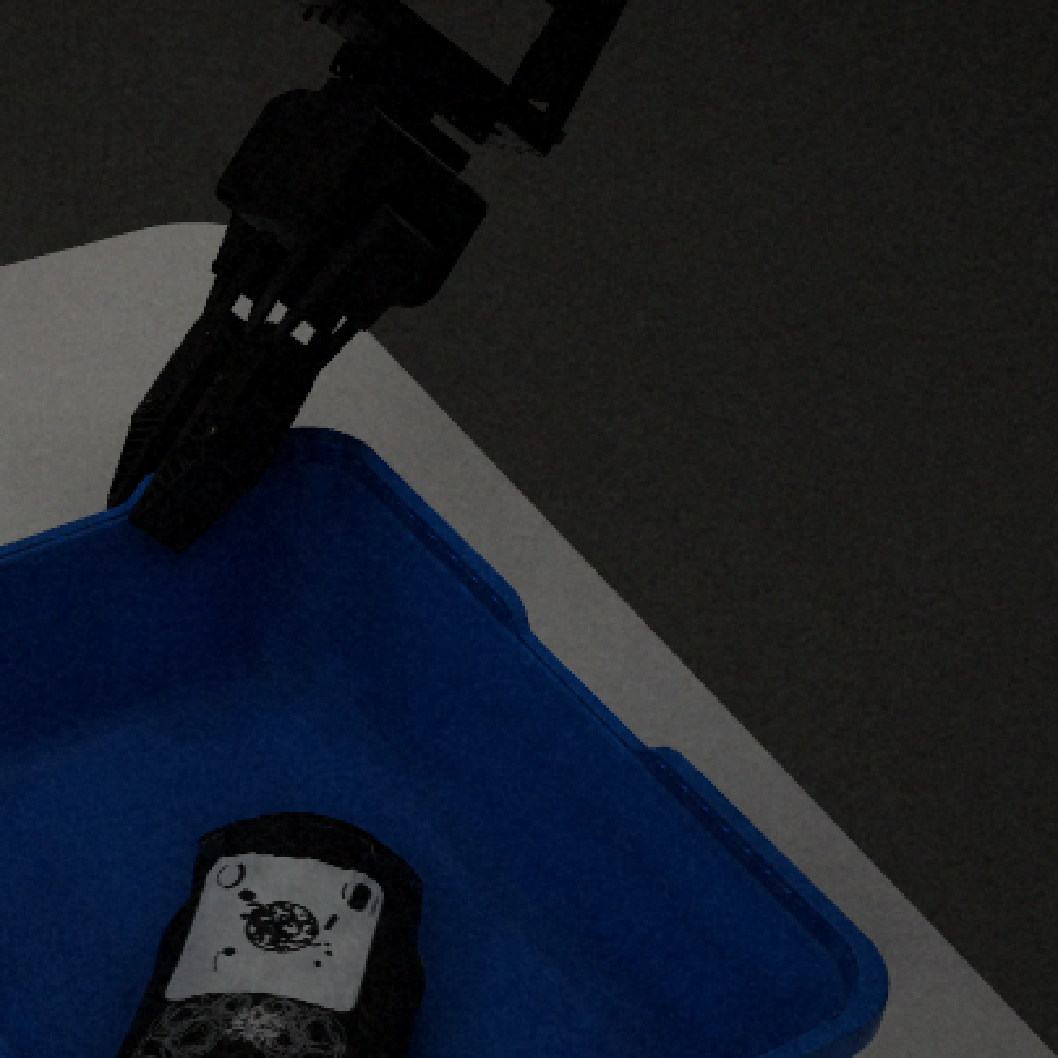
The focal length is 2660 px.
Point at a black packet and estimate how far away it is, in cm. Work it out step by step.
Location: (225, 1030)
Endpoints: (154, 967), (409, 1044)
Size in pixels = √((409 - 154)² + (1044 - 967)²) = 266 px
Real size ≈ 8.2 cm
Distance = focal length × real size / size in pixels = 2660 × 8.2 / 266 = 82.0 cm
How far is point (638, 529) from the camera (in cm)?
222.1
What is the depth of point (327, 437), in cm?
93.8
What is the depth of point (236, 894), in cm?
82.9
